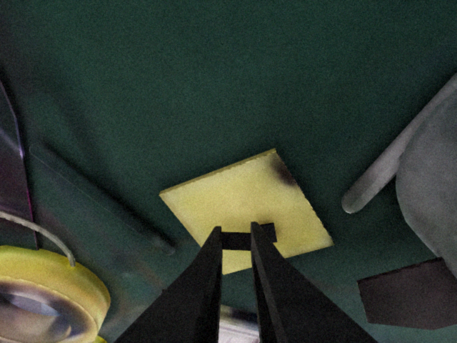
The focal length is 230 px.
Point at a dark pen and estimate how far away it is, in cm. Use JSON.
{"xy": [157, 241], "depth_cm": 13.8}
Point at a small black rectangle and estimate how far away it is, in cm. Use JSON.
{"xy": [240, 238], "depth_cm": 10.9}
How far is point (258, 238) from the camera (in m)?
0.090
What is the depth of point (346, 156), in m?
0.117
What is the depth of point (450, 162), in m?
0.075
